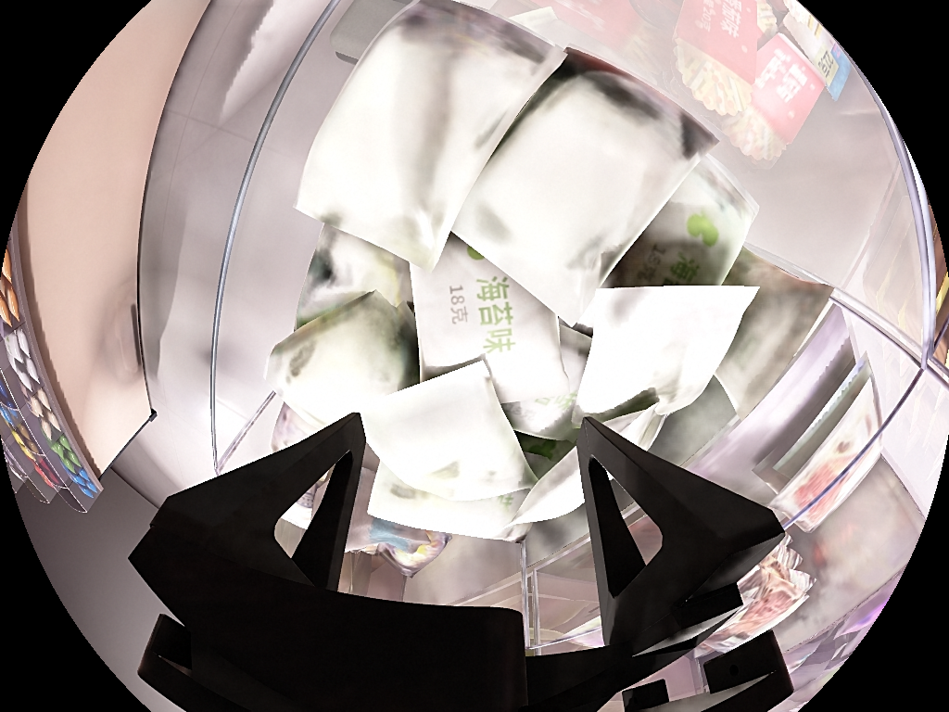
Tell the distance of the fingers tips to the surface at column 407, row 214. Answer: The distance separating the surface at column 407, row 214 from the fingertips is 86 mm.
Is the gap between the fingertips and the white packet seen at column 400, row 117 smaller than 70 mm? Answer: No
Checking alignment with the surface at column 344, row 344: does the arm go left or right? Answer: The surface at column 344, row 344 is positioned to the gripper's left.
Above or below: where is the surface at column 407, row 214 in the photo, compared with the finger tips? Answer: The surface at column 407, row 214 appears above the finger tips in the photo.
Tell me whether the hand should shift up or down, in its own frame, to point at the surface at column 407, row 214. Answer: In gripper coordinates, pointing straight at the surface at column 407, row 214 requires the gripper to move up.
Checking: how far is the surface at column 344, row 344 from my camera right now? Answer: The range from the camera to the surface at column 344, row 344 is 184 mm.
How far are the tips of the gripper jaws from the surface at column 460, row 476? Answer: Right now, the surface at column 460, row 476 is 73 mm from the gripper tips.
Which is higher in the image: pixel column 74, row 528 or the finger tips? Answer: The finger tips are higher in the image.
